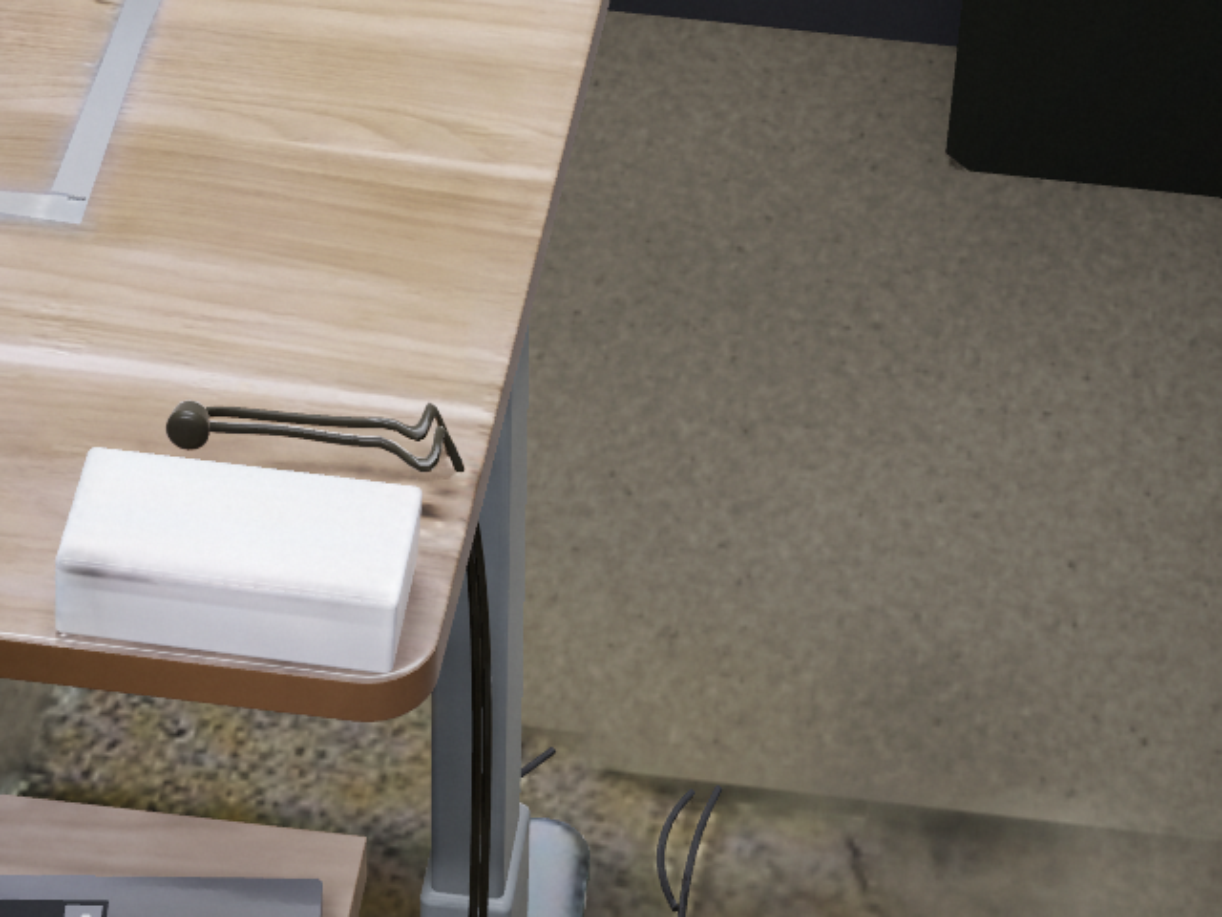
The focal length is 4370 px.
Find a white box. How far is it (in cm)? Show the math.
Position in the image: (207, 560)
Edges: (61, 537), (412, 581)
Apparent span = √((412 - 61)² + (581 - 537)²) = 354 px
True span ≈ 14.5 cm
Distance = focal length × true span / apparent span = 4370 × 14.5 / 354 = 179.0 cm
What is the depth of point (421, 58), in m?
2.102
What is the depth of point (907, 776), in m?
2.961
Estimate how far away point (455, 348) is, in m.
1.947
